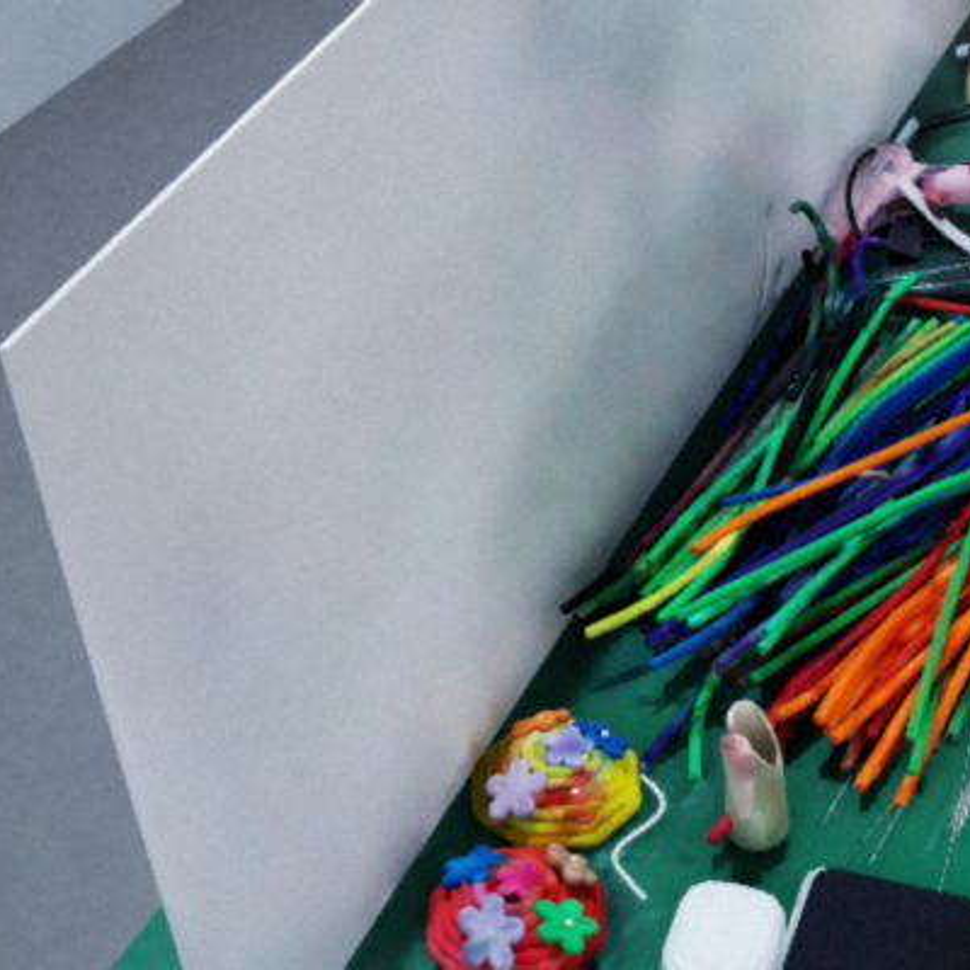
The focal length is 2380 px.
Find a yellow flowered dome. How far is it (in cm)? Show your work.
Position in the image: (525, 772)
Endpoints: (472, 778), (640, 778)
Span in pixels = 640 - 472 = 168 px
True span ~ 8.0 cm
Distance = focal length * true span / span in pixels = 2380 * 8.0 / 168 = 113.3 cm
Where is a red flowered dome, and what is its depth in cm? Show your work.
Position in the image: (529, 898)
Endpoints: (429, 906), (603, 906)
Span in pixels = 603 - 429 = 174 px
True span ~ 7.8 cm
Distance = focal length * true span / span in pixels = 2380 * 7.8 / 174 = 106.7 cm
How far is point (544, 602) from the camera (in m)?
1.192
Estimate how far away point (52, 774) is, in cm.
211.0
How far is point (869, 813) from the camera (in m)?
1.128
